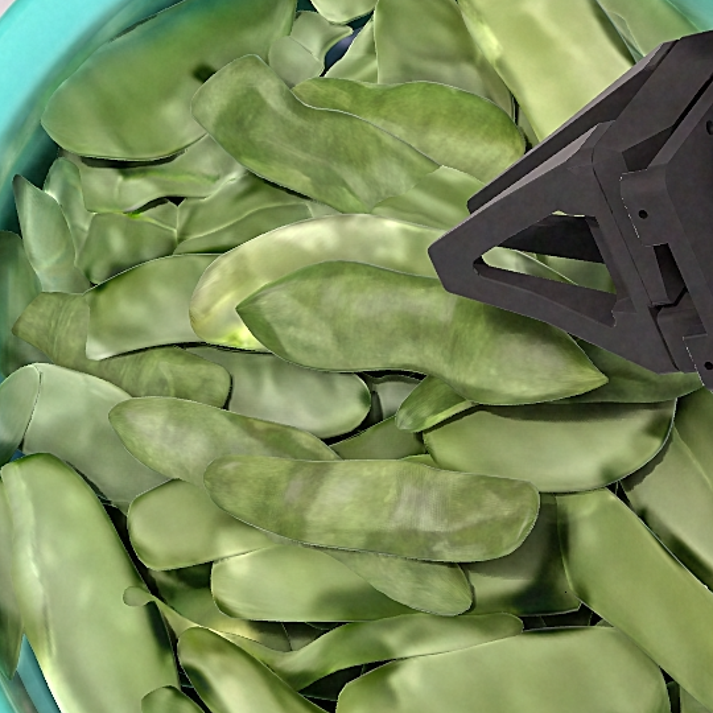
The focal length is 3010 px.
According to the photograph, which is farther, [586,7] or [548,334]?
[586,7]

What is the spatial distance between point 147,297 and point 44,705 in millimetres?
144

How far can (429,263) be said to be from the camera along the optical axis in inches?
35.37

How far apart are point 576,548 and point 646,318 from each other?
135 mm

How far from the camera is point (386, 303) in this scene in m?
0.890

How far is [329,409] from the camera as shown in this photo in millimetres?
899

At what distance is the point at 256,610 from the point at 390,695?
47mm

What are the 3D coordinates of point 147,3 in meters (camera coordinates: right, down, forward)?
(-0.064, -0.108, 0.920)

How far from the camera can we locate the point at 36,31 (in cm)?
90.3

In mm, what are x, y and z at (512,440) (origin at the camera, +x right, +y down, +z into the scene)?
(46, 25, 892)

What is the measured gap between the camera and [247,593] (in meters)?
0.890

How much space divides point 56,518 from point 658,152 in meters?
0.237

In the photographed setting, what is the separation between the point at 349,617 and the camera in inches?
34.90

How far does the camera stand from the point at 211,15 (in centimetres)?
93.6

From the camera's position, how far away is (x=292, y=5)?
952 millimetres
